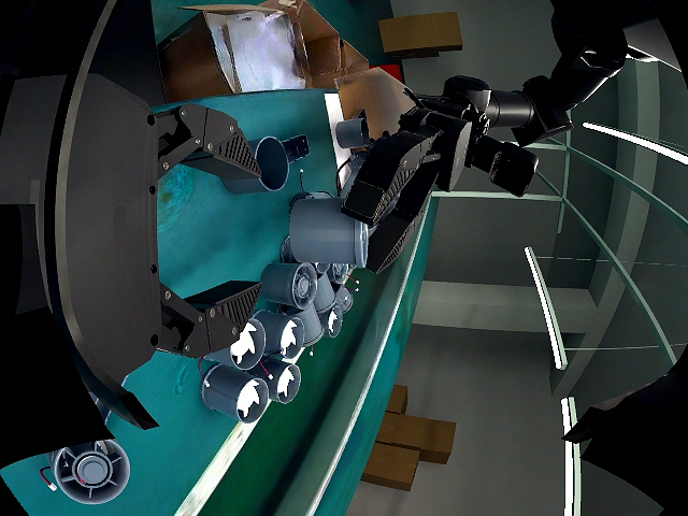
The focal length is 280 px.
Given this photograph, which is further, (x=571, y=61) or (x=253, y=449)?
(x=253, y=449)

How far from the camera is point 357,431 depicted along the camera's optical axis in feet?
2.526

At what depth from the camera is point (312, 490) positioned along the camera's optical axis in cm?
51.2

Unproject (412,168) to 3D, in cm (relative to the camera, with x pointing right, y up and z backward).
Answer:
(5.3, 6.9, -20.4)

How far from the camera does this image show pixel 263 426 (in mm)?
367

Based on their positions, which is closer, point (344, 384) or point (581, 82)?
point (581, 82)

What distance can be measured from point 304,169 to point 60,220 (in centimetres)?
45.4

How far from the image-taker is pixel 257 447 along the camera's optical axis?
349mm

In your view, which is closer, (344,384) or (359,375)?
(344,384)

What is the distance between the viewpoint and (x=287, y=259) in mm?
389

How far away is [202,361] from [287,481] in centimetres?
36.3

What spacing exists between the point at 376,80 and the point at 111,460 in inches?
40.23

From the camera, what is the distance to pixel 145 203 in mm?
68

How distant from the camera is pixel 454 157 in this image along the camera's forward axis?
0.244m

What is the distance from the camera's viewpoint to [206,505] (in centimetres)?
23.7

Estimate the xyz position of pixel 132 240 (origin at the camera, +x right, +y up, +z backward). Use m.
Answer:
(-0.060, 0.005, -0.063)

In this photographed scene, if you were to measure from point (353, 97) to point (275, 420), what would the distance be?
2.294 ft
